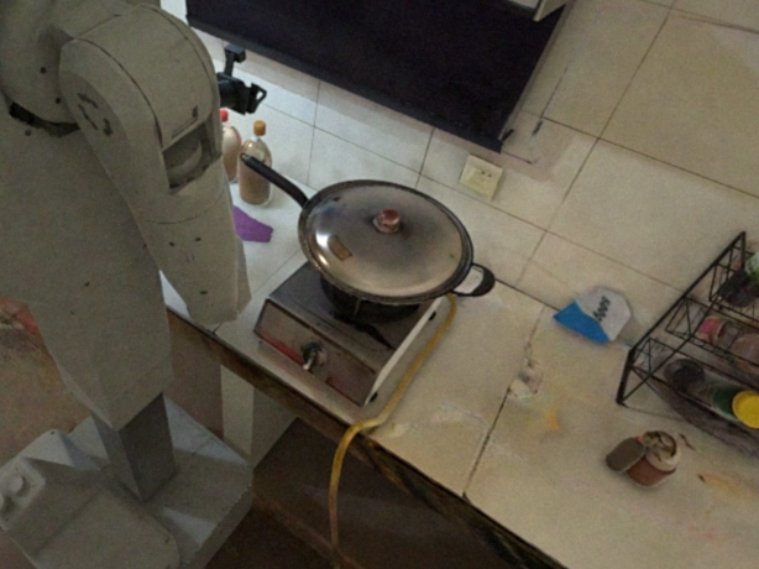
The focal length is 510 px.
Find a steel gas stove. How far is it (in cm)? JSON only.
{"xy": [312, 334], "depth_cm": 103.1}
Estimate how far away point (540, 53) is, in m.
0.925
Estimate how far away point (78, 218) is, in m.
0.659
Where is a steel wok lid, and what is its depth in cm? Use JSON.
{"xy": [350, 243], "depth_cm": 99.6}
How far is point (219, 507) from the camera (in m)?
1.349
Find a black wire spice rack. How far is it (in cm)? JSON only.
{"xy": [725, 252], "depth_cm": 98.6}
